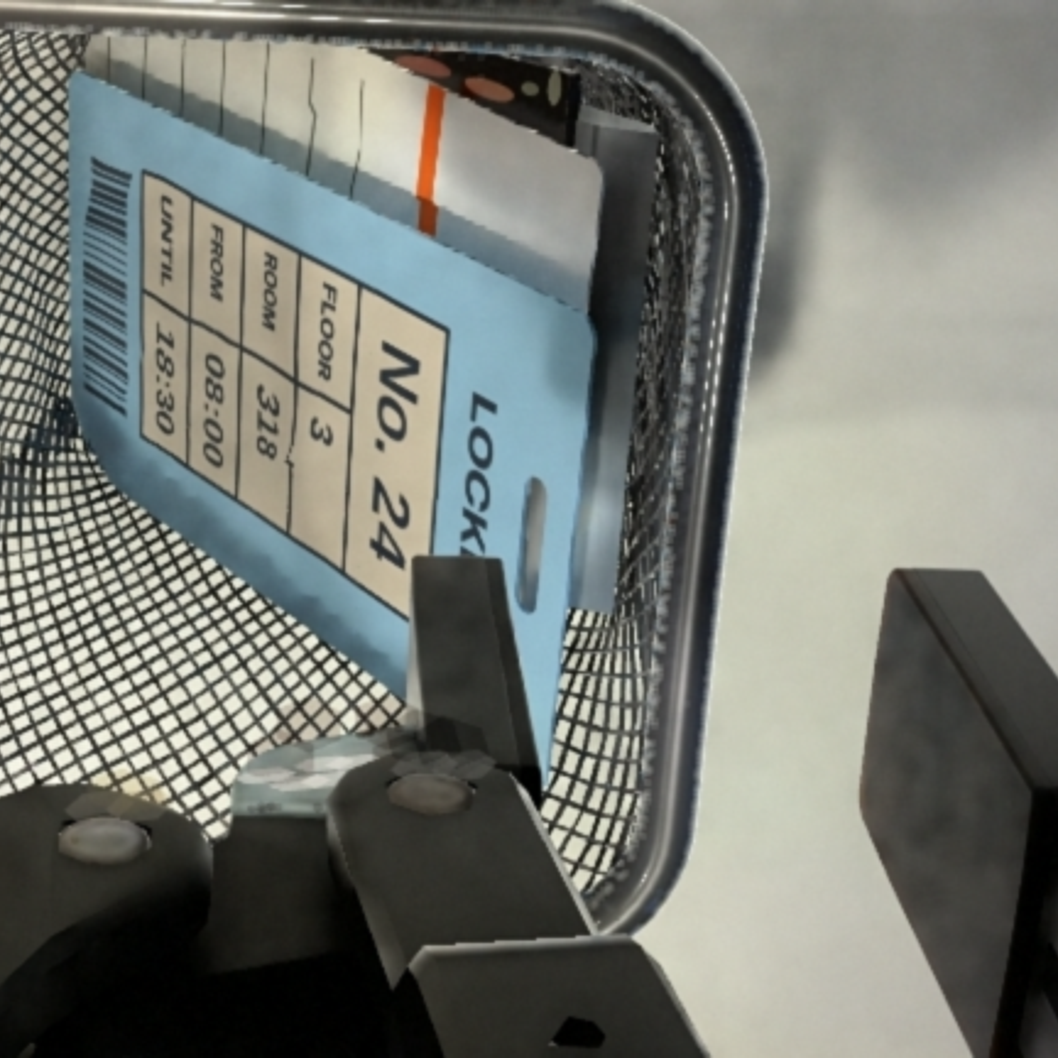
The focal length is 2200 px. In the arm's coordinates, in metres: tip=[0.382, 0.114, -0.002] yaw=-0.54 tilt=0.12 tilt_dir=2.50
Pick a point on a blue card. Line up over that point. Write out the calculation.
Blue card: pixel (194, 353)
Where the gripper would land: (670, 521)
Error right in the picture ≈ -0.057 m
Error up in the picture ≈ -0.008 m (measured in the arm's xy plane; from this camera angle, the point appears above the landing spot)
Picture right, in the arm's axes = (cos(yaw), sin(yaw)) = (cos(-0.54), sin(-0.54)) = (0.858, -0.514)
Picture up, in the arm's axes = (-sin(yaw), cos(yaw)) = (0.514, 0.858)
Move = error right × picture right + error up × picture up = -0.057 × (0.858, -0.514) + (-0.008) × (0.514, 0.858) = (-0.053, 0.022) m
Goal = tip + move = (0.382, 0.114) + (-0.053, 0.022) = (0.329, 0.136) m
Distance to move = √((-0.053)² + 0.022²) = 0.057 m
Lined up to begin with (within 0.02 m)? 0.057 ≥ 0.02, so no
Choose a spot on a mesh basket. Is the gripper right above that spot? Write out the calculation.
Mesh basket: pixel (657, 819)
Where the gripper would land: (670, 521)
Error right in the picture ≈ 0.002 m
Error up in the picture ≈ -0.029 m
Picture right, in the arm's axes = (cos(yaw), sin(yaw)) = (cos(-0.54), sin(-0.54)) = (0.858, -0.514)
Picture up, in the arm's axes = (-sin(yaw), cos(yaw)) = (0.514, 0.858)
Move = error right × picture right + error up × picture up = 0.002 × (0.858, -0.514) + (-0.029) × (0.514, 0.858) = (-0.013, -0.026) m
Goal = tip + move = (0.382, 0.114) + (-0.013, -0.026) = (0.369, 0.088) m
Distance to move = √((-0.013)² + (-0.026)²) = 0.029 m
Lined up (within 0.02 m)? 0.029 ≥ 0.02, so no
